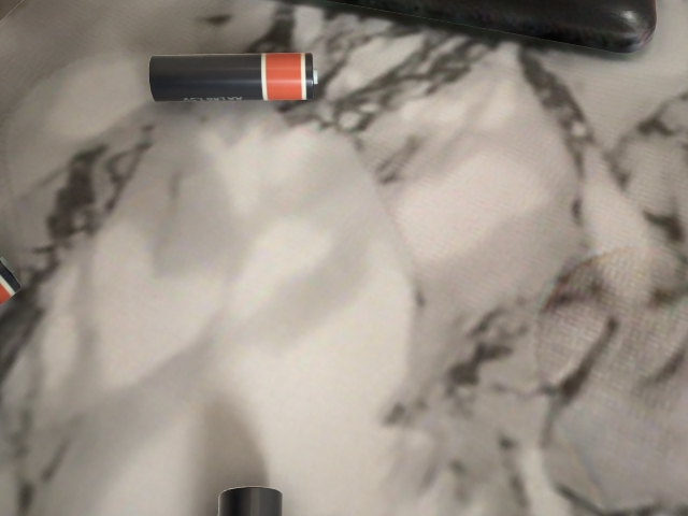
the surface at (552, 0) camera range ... 23.8 cm
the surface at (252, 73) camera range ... 21.9 cm
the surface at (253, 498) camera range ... 15.7 cm
